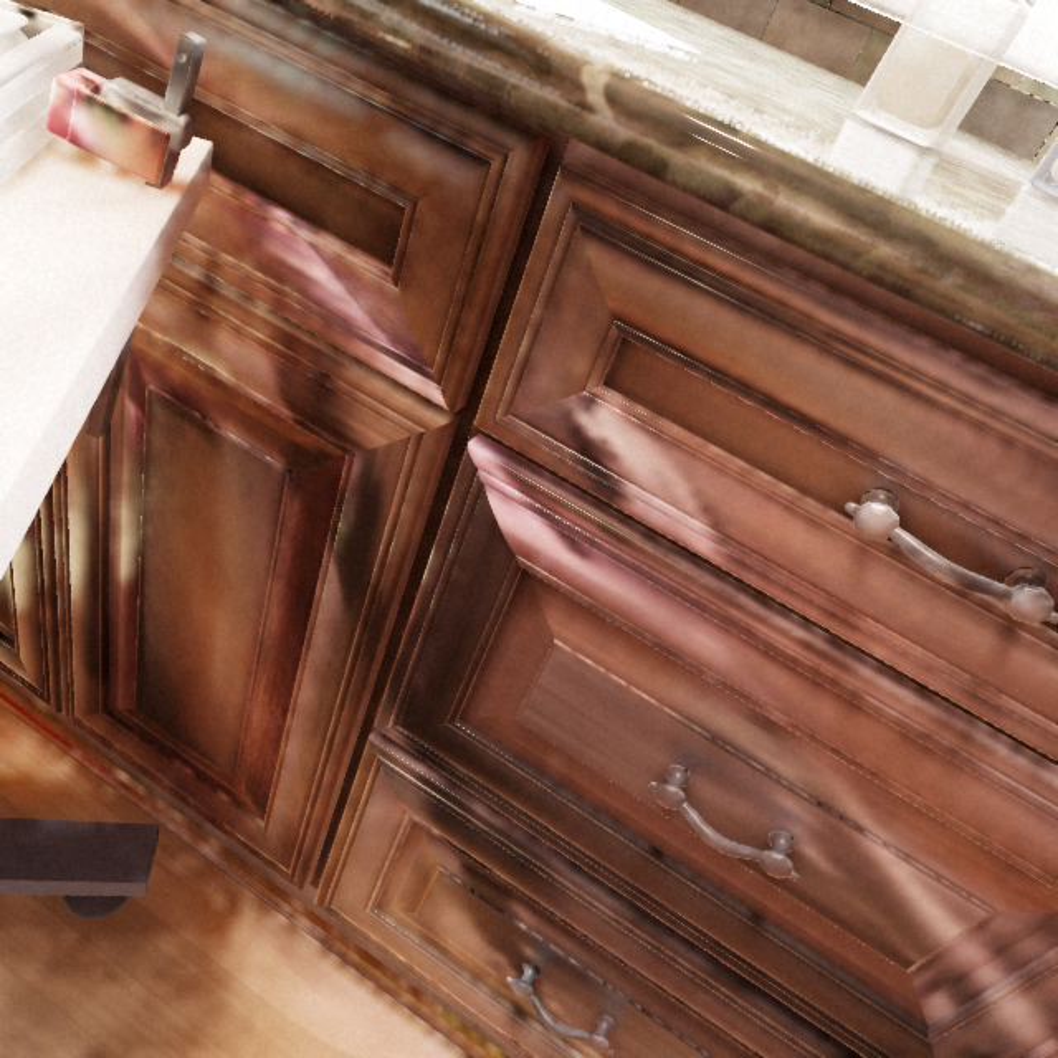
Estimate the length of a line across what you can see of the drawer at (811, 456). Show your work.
True size ~ 15.1 cm
Edges: (742, 578), (891, 319)
Size in the image = sqrt((891 - 742)**2 + (578 - 319)**2) = 299 px
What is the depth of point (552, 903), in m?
0.649
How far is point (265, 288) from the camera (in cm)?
50.4
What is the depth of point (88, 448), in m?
0.648
